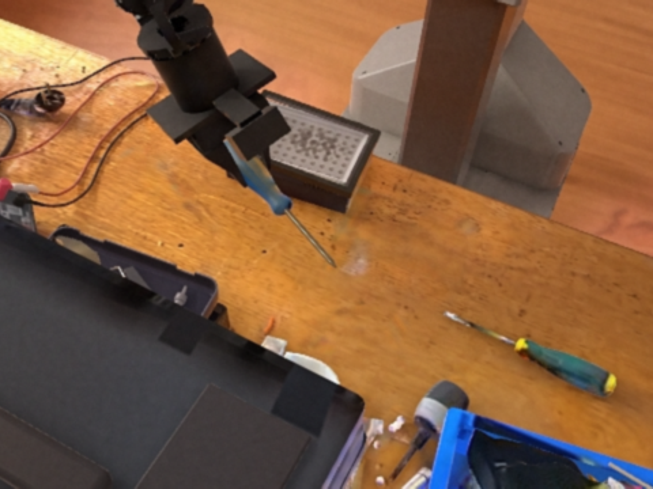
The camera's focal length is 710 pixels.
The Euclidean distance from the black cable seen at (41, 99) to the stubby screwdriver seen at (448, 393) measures 56 centimeters.
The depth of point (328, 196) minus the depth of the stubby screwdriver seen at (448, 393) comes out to 15 centimeters.
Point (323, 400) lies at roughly 40 centimeters from the camera.
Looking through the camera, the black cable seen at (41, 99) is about 81 centimeters away.
